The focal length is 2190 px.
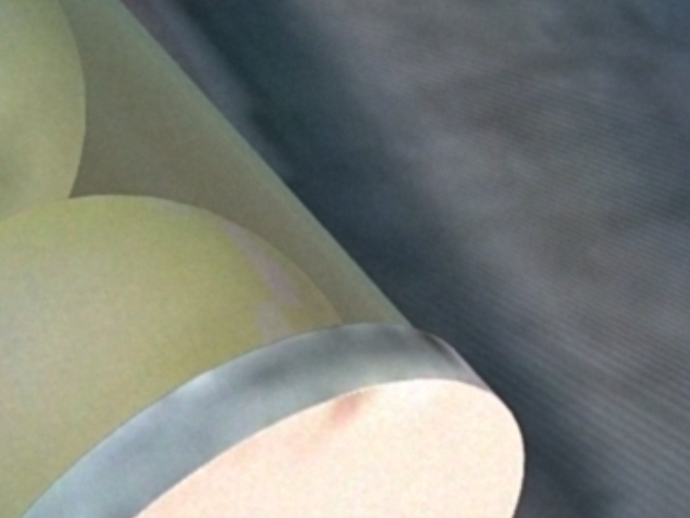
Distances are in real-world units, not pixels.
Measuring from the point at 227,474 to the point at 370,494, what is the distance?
0.086 feet

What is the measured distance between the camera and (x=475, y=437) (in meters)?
0.252

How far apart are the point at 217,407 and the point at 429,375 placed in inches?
1.01

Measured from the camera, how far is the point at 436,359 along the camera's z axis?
243mm

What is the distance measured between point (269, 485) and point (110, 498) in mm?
18

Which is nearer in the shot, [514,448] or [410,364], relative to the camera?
[410,364]

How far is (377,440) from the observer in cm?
23.9

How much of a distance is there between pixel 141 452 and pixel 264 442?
13 millimetres

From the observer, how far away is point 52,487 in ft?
0.738

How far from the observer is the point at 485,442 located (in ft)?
0.833

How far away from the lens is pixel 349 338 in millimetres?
236

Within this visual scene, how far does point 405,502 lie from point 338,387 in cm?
2.8

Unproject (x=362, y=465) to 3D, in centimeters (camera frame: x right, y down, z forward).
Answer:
(0.2, 2.3, 24.0)

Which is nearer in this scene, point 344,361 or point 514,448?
point 344,361

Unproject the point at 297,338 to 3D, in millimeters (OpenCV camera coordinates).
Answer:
(-5, 8, 233)

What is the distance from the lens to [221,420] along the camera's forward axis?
0.736ft

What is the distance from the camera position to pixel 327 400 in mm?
227

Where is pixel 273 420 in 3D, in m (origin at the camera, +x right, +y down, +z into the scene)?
(-0.007, 0.017, 0.224)

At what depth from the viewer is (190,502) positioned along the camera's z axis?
8.82 inches
